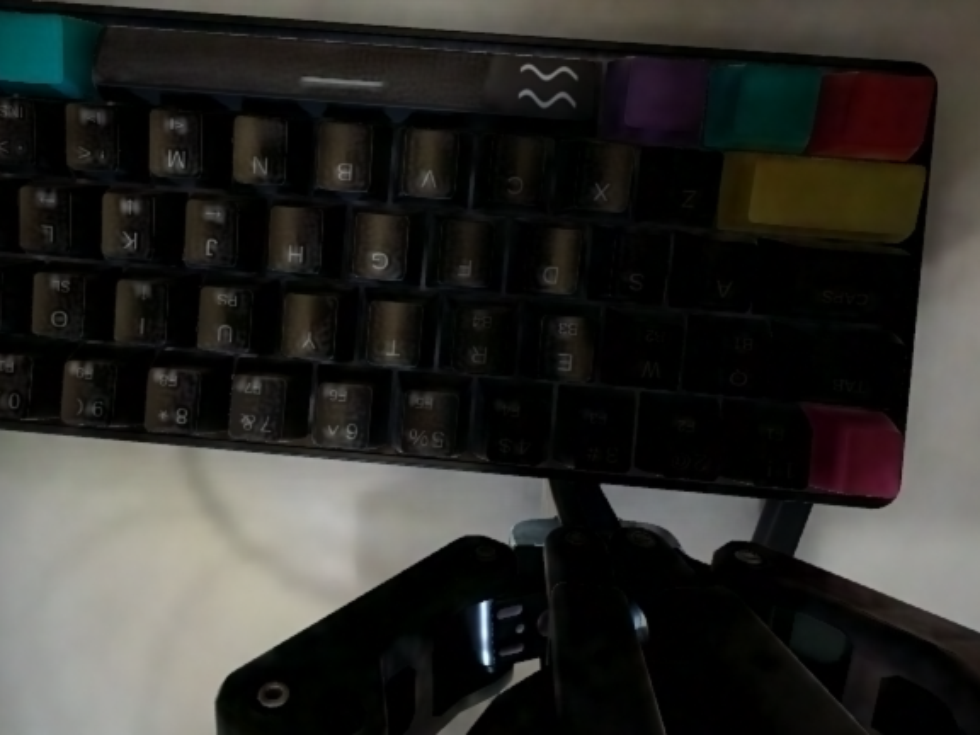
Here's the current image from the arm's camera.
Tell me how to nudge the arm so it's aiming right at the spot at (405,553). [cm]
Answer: Left: 4.3 cm; down: 2.1 cm.
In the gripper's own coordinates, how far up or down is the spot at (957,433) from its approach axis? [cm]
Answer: Up: 1.7 cm.
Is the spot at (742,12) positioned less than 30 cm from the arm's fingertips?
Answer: Yes.
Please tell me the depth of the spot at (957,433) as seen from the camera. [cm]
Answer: Approx. 17.2 cm.
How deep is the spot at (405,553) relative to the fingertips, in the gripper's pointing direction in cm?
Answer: Approx. 0.7 cm.
